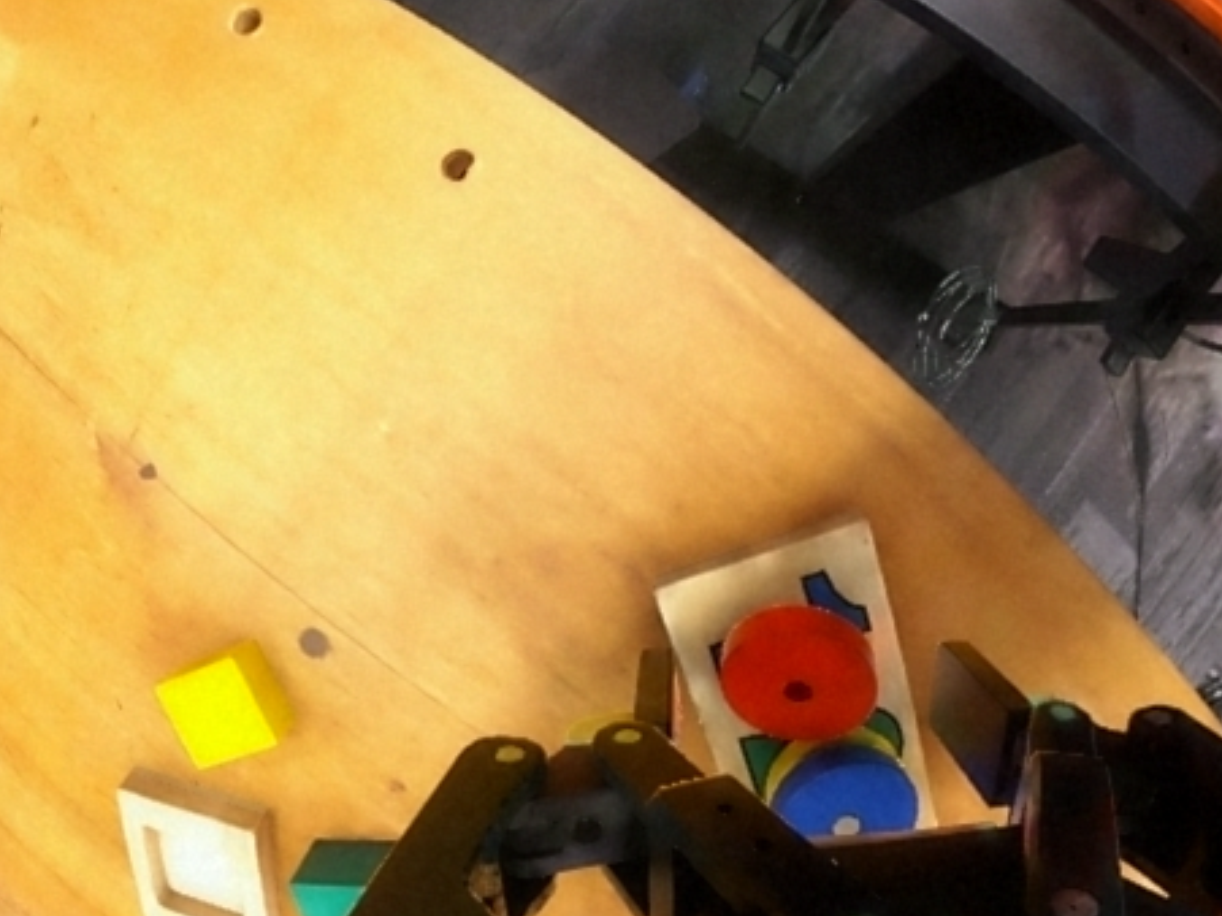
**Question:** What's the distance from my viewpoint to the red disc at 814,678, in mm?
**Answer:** 162 millimetres

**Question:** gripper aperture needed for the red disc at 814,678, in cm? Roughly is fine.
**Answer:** 3 centimetres

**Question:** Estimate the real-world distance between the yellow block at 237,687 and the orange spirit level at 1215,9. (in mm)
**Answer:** 395 millimetres

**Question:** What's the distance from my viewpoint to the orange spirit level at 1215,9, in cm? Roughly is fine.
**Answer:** 17 centimetres

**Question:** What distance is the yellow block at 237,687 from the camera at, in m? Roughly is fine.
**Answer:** 0.18 metres

